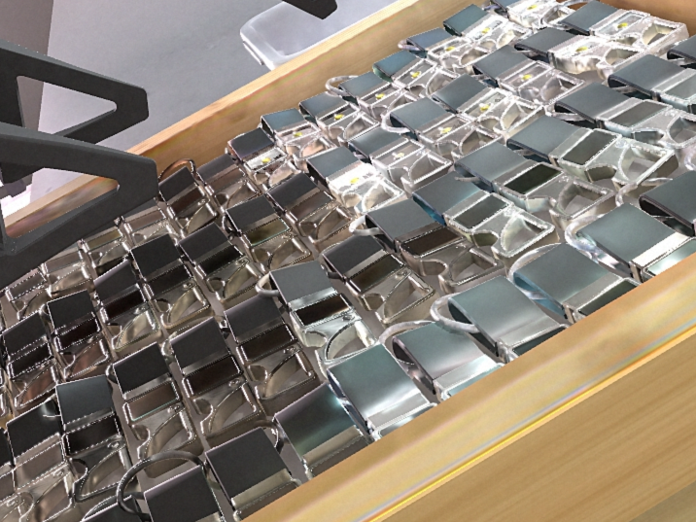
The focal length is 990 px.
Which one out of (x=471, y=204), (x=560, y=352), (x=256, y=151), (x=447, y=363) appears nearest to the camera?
(x=560, y=352)

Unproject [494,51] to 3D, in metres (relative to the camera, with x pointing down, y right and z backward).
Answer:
(-0.109, 0.075, -0.518)

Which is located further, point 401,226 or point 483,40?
point 483,40

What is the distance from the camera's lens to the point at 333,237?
426 mm

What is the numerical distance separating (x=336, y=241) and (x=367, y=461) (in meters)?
0.180

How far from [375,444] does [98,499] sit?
0.122 metres

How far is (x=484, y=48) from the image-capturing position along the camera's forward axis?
0.528 metres

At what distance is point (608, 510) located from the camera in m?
0.262

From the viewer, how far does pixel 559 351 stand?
0.867ft

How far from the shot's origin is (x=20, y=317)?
486 mm

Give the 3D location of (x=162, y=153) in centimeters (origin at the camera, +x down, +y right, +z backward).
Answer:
(-6.3, -10.8, -57.4)

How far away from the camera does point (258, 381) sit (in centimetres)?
37.2

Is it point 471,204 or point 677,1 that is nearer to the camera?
point 471,204

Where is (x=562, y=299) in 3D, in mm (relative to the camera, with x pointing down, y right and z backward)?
(12, 68, -320)

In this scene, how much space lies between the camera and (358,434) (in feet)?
0.993

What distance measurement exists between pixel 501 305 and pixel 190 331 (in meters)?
0.136

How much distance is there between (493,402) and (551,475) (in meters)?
0.023

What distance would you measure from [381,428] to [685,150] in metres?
0.162

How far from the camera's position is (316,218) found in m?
0.445

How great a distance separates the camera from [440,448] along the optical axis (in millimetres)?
251

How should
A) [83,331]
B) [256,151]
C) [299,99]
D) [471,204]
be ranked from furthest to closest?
[299,99] > [256,151] > [83,331] > [471,204]

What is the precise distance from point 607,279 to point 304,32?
21.42 inches

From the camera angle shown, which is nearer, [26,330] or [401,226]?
[401,226]
